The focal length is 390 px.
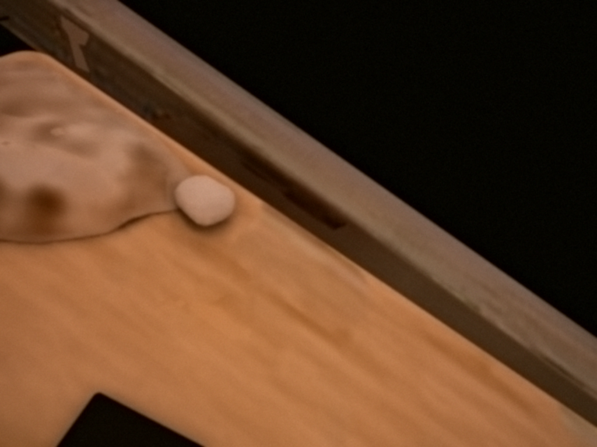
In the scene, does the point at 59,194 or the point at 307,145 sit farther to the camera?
the point at 307,145

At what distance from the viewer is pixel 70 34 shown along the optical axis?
2.649 feet

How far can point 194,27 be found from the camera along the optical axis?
78.0cm

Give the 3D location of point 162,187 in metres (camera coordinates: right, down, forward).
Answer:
(-0.083, -0.022, 0.235)

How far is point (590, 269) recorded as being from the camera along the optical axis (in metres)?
0.629

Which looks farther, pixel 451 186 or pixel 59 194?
pixel 451 186

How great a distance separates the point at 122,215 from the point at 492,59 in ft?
1.745

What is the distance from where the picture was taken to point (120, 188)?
0.712ft

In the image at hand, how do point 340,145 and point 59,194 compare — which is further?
point 340,145

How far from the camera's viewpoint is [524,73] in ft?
1.708

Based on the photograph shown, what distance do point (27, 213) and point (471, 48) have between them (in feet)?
1.850

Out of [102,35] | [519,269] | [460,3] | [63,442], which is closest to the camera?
[63,442]

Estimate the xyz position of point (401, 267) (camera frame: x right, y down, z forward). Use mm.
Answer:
(182, 78, 682)

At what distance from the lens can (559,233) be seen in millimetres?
623

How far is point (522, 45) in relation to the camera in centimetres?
50.5

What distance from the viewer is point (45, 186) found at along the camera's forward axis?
0.196 metres

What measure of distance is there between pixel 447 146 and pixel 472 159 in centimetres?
4.5

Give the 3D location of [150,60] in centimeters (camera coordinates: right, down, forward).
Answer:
(-29.5, -32.4, 76.5)

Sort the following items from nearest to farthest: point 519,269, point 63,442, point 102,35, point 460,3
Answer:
point 63,442 < point 460,3 < point 519,269 < point 102,35

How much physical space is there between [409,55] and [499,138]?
18.7 cm

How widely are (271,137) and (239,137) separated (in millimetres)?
64

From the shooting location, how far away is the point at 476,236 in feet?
2.328

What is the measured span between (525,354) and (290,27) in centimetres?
68.5
